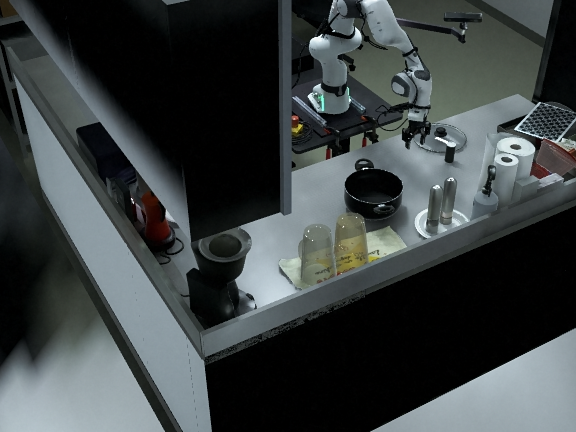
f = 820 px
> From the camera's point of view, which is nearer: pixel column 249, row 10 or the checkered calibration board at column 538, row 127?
pixel column 249, row 10
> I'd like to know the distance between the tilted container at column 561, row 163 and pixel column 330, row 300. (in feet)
approx. 3.9 feet
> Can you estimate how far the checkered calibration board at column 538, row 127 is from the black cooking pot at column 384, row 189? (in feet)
approx. 2.6 feet
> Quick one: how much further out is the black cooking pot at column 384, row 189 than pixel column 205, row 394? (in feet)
approx. 1.8 feet
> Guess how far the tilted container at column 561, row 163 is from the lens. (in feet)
approx. 11.2 feet
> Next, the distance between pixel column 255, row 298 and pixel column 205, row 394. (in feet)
approx. 1.3 feet
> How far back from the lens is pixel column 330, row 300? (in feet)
approx. 9.7 feet
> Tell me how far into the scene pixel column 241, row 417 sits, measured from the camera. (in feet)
approx. 10.2 feet
